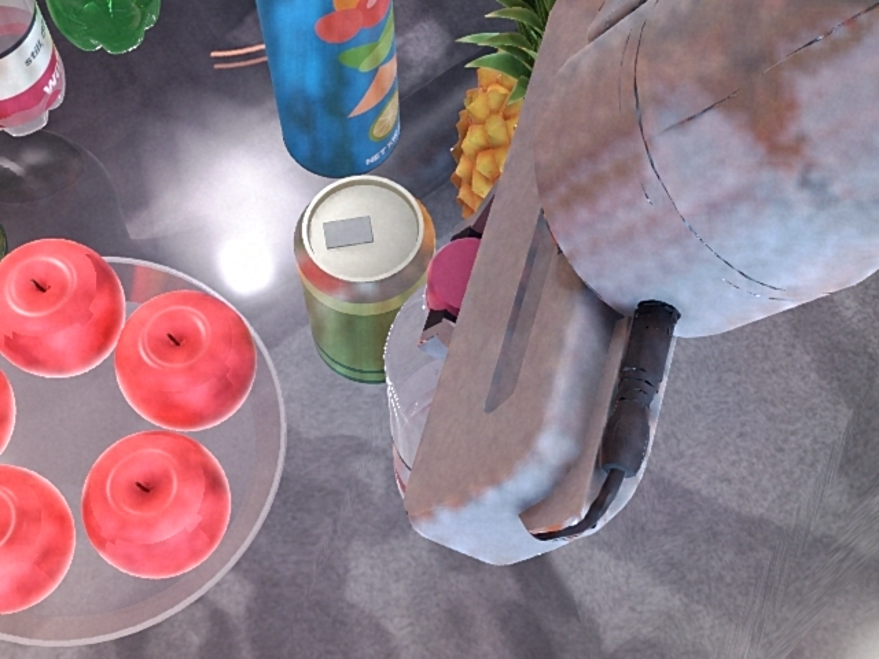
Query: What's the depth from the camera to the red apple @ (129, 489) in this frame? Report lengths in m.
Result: 0.635
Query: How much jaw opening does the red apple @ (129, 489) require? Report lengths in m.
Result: 0.068
